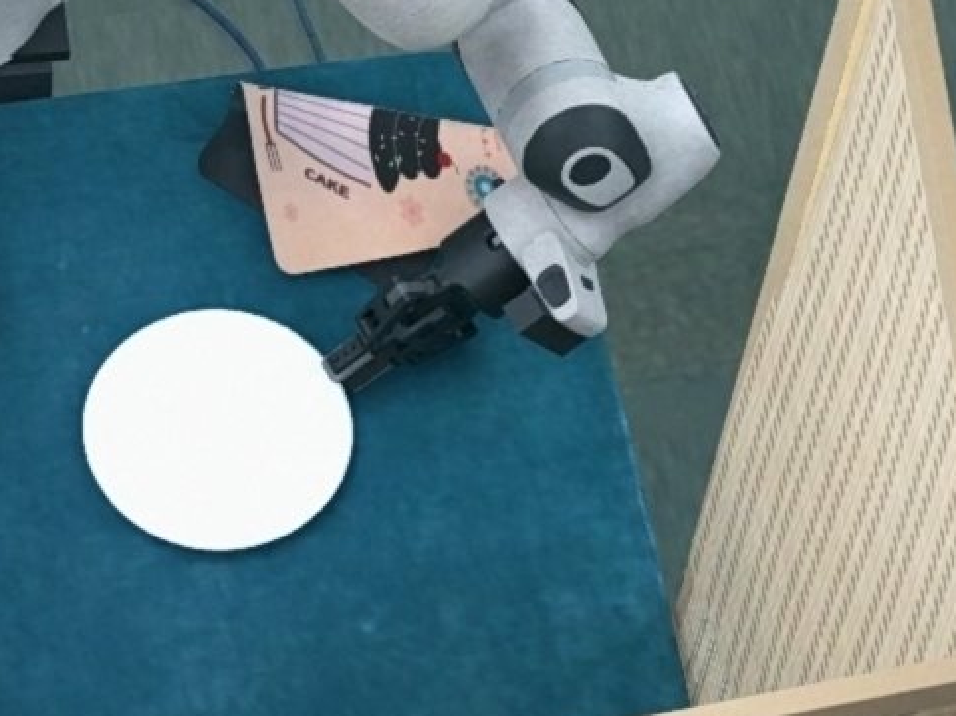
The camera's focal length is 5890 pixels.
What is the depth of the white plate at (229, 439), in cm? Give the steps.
Physical size ≈ 20.5 cm
Edges: (83, 429), (353, 429)
Apparent size = 353 − 83 = 270 px
Depth = focal length × physical size ÷ apparent size = 5890 × 20.5 ÷ 270 = 447.2 cm
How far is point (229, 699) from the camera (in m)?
4.41
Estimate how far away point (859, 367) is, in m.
3.80
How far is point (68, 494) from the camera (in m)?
4.48
